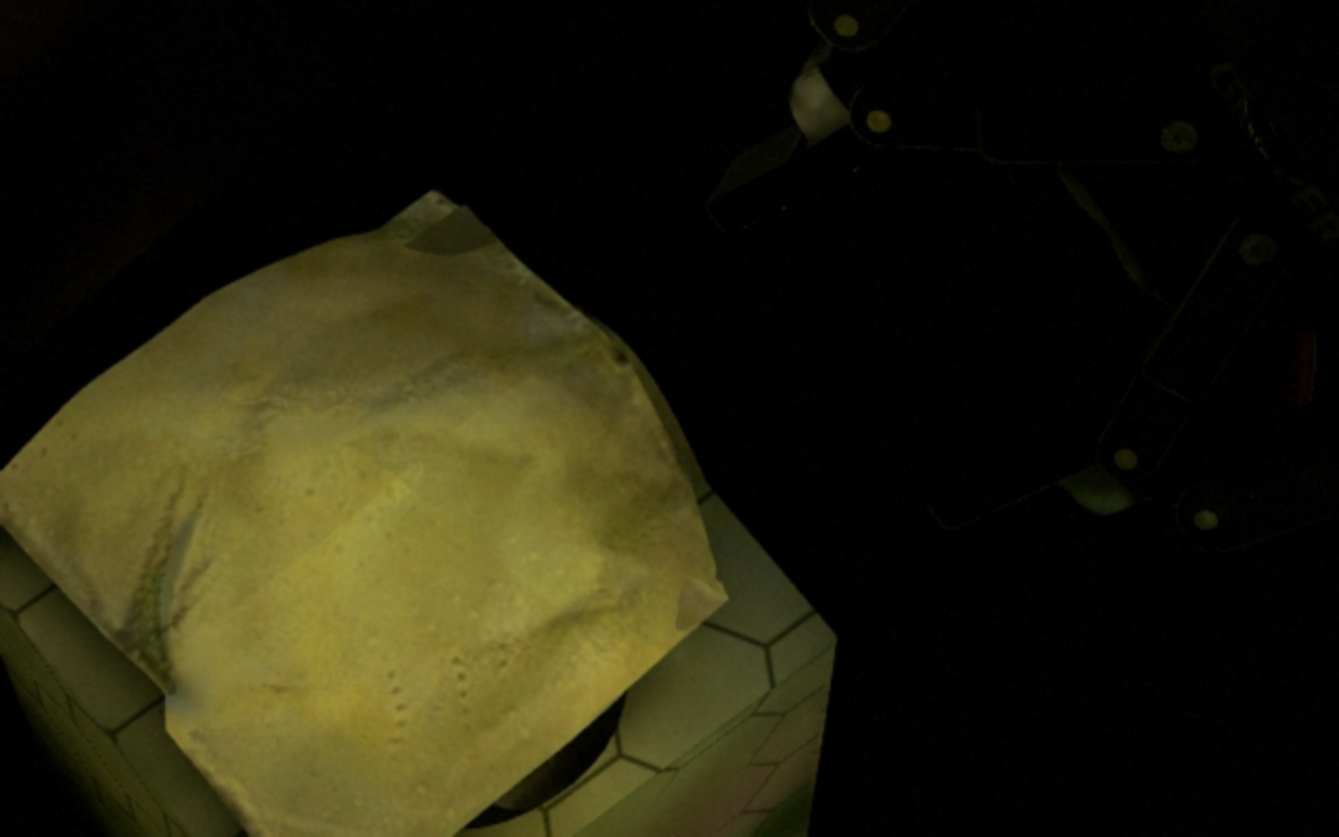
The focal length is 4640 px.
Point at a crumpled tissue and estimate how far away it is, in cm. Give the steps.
Location: (293, 515)
Opposite edges: (199, 301), (560, 748)
Size in pixels = sqrt((560 - 199)**2 + (748 - 301)**2) = 575 px
Real size ~ 10.6 cm
Distance from the camera = focal length * real size / size in pixels = 4640 * 10.6 / 575 = 85.5 cm
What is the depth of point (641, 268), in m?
0.987
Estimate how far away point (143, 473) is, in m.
0.814
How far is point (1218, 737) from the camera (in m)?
0.947
